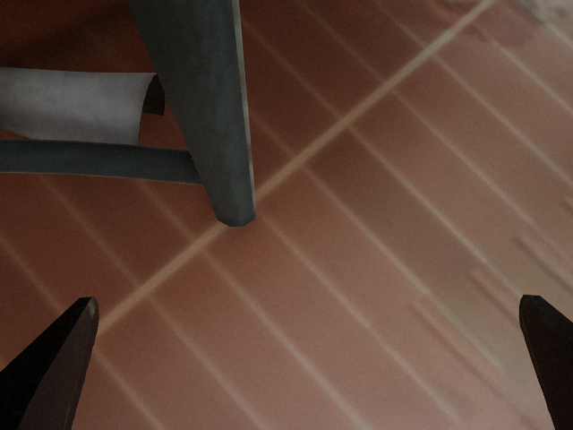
The spot at pixel column 224, row 190 appears at a camera distance of 33.9 cm.
Comparing the blue-grey stool located at column 209, row 38 and the spot at pixel column 221, row 175, the more distant object is the spot at pixel column 221, row 175.
The depth at the spot at pixel column 151, row 176 is 33.8 cm.
A string stretched from the blue-grey stool located at column 209, row 38 to the spot at pixel column 151, row 176 would measure 12.2 cm.
